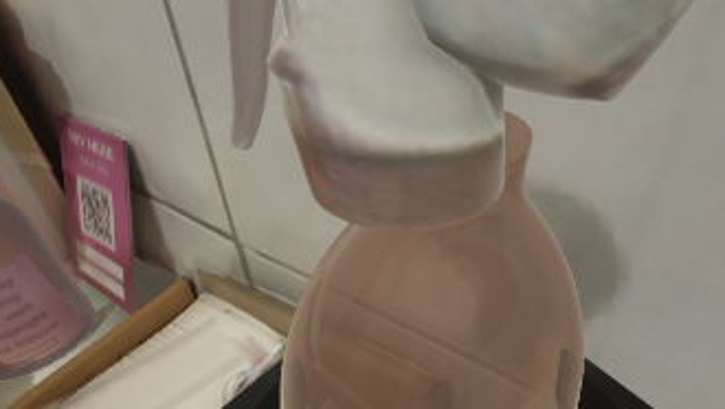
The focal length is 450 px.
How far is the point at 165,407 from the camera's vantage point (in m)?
0.284

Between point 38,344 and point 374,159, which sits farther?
point 38,344

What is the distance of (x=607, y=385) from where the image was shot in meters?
0.077

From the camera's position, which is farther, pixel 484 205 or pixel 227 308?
pixel 227 308

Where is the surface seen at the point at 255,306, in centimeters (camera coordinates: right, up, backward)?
(-7.0, -7.0, -33.0)

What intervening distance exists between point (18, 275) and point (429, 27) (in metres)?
0.414

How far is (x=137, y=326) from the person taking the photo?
0.323 meters

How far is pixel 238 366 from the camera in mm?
298

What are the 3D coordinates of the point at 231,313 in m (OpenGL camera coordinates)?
(-0.087, -0.075, -0.334)

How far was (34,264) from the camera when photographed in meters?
0.377

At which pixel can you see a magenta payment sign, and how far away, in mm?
[110, 216], 408 mm

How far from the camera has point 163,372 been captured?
12.04 inches

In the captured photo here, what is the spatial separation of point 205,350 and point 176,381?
0.023m

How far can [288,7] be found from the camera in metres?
0.047

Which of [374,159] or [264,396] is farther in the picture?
[264,396]

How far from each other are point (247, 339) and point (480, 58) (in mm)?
300

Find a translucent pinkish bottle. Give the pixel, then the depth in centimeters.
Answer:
[12, 280], 36.4 centimeters

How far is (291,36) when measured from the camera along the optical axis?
5.0 cm

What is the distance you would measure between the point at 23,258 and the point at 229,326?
0.165 m
